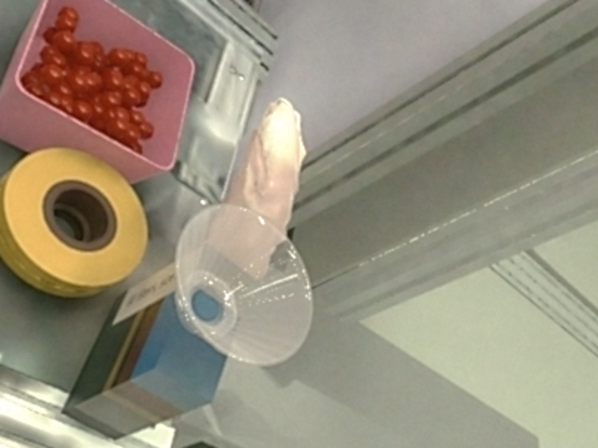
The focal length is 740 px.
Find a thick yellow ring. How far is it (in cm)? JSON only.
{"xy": [98, 260], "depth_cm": 57.2}
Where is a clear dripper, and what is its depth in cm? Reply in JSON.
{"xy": [257, 257], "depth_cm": 54.3}
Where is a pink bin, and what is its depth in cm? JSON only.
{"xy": [106, 83], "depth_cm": 62.0}
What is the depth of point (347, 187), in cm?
67.6
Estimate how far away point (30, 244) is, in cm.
53.4
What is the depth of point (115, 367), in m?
0.530
